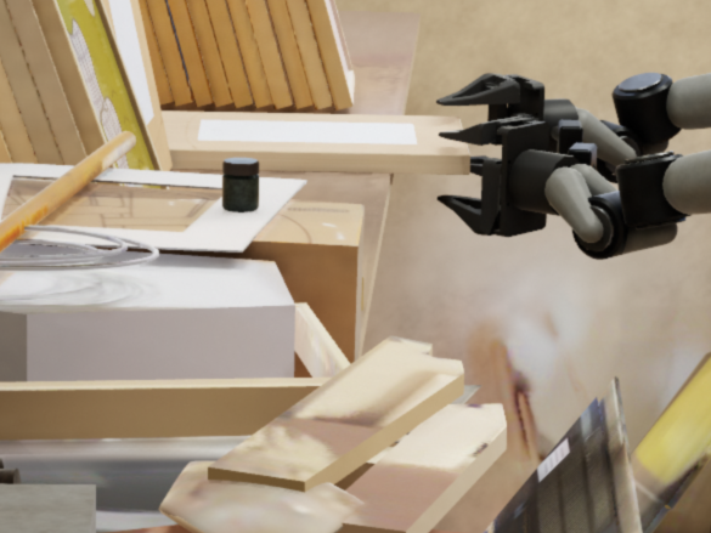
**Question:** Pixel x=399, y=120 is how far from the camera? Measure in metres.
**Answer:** 2.99 meters

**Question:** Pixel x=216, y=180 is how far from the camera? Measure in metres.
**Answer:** 2.23 meters

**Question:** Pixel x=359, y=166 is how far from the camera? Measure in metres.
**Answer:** 2.82 meters

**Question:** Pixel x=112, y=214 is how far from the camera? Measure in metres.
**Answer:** 2.11 meters

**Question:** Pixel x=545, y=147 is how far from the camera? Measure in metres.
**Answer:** 2.81 meters

